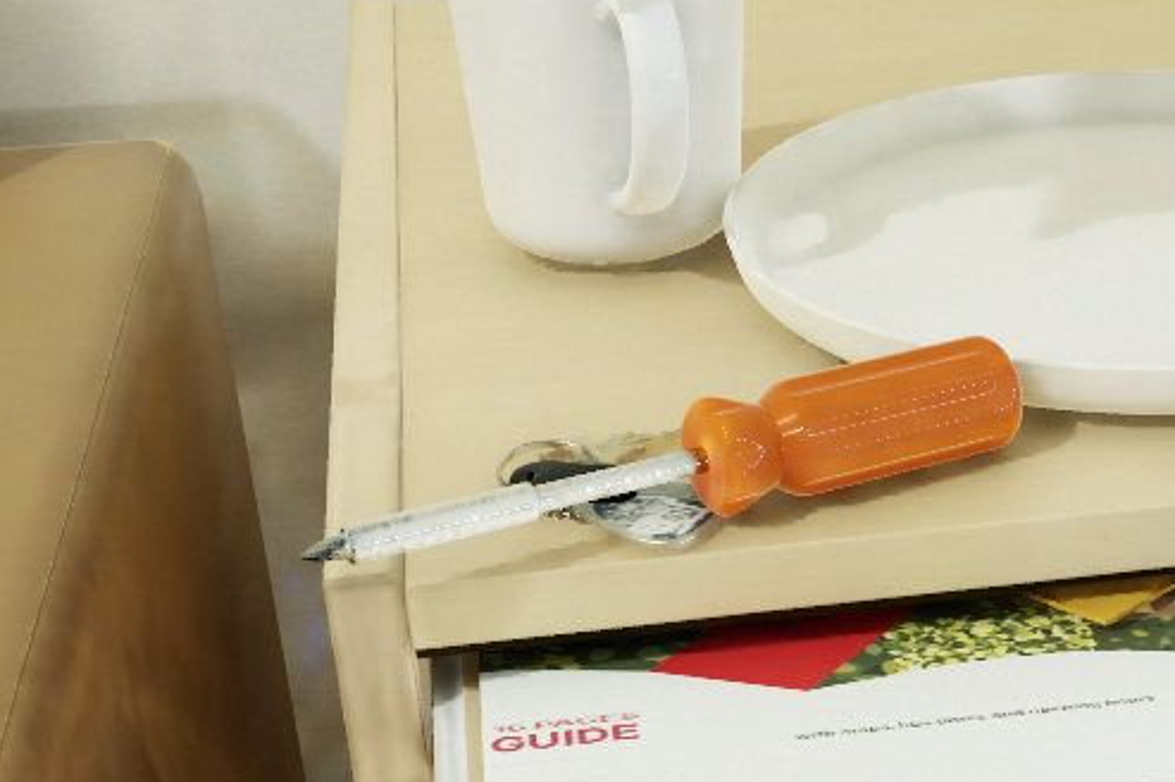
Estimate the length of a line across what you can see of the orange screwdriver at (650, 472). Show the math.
Real span: about 18.8 cm
Edges: (304, 560), (1020, 379)
Apparent span = sqrt((1020 - 304)^2 + (560 - 379)^2) = 739 px
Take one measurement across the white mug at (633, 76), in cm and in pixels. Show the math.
Real span: about 8.4 cm
Edges: (462, 76), (740, 76)
Apparent span = 740 - 462 = 278 px
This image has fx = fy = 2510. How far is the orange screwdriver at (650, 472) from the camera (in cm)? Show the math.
Distance from the camera = focal length * real span / apparent span = 2510 * 18.8 / 739 = 63.9 cm
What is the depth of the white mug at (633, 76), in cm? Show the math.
Distance from the camera = focal length * real span / apparent span = 2510 * 8.4 / 278 = 75.8 cm
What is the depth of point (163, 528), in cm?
86.6
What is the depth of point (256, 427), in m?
1.35
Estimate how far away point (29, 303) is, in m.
0.88
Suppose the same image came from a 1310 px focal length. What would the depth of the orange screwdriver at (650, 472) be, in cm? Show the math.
Distance from the camera = focal length * real span / apparent span = 1310 * 18.8 / 739 = 33.3 cm
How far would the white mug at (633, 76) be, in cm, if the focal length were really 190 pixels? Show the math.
Distance from the camera = focal length * real span / apparent span = 190 * 8.4 / 278 = 5.7 cm
